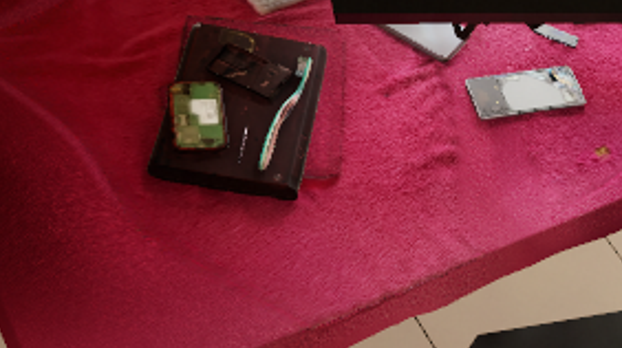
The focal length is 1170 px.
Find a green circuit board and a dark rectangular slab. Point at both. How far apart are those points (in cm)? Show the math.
Green circuit board: pixel (192, 126), depth ≈ 143.0 cm
Dark rectangular slab: pixel (292, 135), depth ≈ 146.2 cm
Difference across the image ≈ 11.6 cm
Depth difference = 146.2 - 143.0 = 3.2 cm
Total distance = √(difference across the image² + depth difference²) = √(11.6² + 3.2²) = 12.0 cm
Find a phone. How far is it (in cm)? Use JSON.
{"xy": [497, 95], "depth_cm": 158.5}
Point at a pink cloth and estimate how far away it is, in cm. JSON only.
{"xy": [113, 327], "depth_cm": 129.0}
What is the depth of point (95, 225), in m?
1.32
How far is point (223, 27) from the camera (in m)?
1.55
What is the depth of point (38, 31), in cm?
145.8
